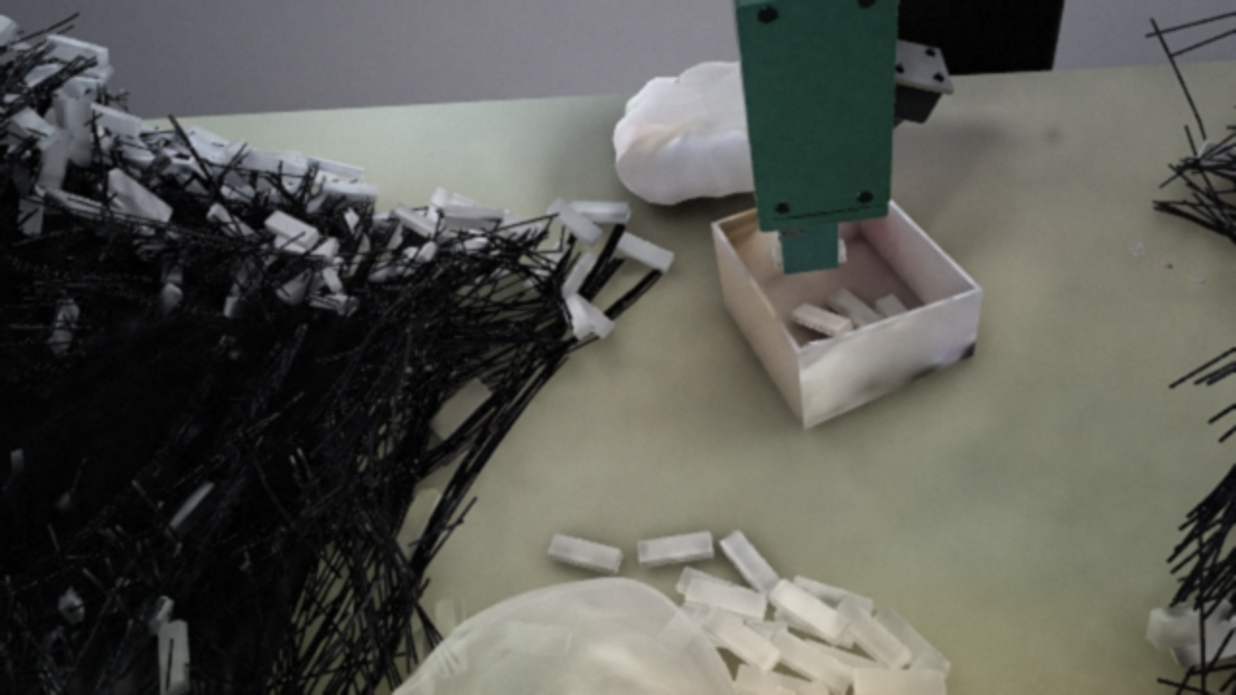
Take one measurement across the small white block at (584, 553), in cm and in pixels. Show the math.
Physical span: about 3.3 cm
Edges: (550, 544), (619, 563)
Span in pixels = sqrt((619 - 550)^2 + (563 - 544)^2) = 72 px
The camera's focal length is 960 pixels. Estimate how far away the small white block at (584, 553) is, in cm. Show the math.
Depth = focal length * physical span / span in pixels = 960 * 3.3 / 72 = 44.0 cm
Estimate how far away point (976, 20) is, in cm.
59.6
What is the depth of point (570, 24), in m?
2.057
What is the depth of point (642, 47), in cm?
195.1
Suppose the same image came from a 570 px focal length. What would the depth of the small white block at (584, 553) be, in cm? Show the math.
Depth = focal length * physical span / span in pixels = 570 * 3.3 / 72 = 26.1 cm
